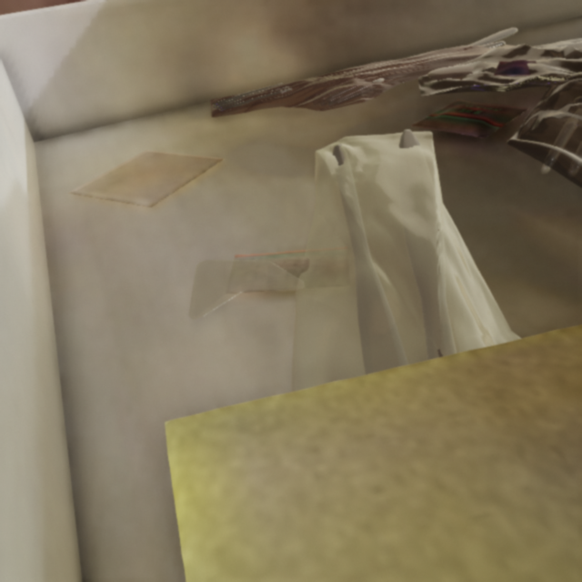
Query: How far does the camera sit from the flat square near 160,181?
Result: 20.5 cm
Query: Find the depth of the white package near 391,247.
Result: 12.9 cm
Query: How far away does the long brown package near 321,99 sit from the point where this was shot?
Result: 25.2 cm
